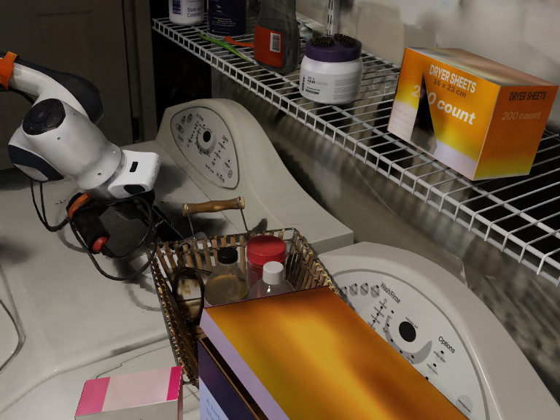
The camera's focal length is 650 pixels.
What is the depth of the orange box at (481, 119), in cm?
85.8
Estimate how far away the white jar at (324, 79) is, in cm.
105.9
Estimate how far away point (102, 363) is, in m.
0.964
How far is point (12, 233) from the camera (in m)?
1.245
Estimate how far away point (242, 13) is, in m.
1.338
